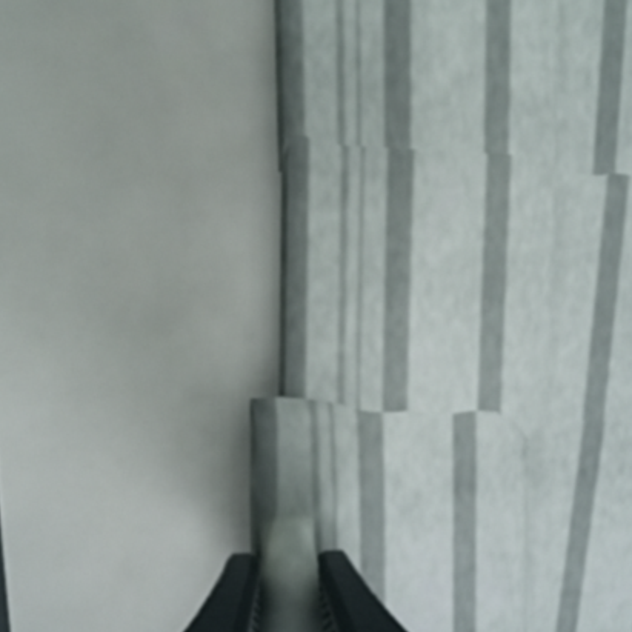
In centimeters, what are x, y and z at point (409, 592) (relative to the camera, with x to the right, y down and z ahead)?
(2.3, 6.9, 12.8)

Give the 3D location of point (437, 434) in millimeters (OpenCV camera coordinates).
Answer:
(30, 30, 133)

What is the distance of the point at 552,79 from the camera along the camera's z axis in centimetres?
14.3

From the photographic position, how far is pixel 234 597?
0.288 ft

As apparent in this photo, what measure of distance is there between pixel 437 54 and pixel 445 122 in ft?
0.05

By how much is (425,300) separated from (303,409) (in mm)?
41

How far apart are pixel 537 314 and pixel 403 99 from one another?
63mm

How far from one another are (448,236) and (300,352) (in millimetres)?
47

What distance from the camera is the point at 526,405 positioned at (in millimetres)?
141

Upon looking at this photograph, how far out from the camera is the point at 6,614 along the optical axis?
2.538 ft

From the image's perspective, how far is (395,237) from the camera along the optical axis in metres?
0.13

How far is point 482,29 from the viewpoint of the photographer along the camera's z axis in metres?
0.14

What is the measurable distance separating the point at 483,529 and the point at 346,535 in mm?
41

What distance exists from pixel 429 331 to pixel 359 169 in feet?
0.14

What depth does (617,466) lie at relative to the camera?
5.85 inches

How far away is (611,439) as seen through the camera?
0.15 meters

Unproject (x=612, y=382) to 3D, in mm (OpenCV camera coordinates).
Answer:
(80, 19, 148)

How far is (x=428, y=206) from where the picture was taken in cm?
13.4
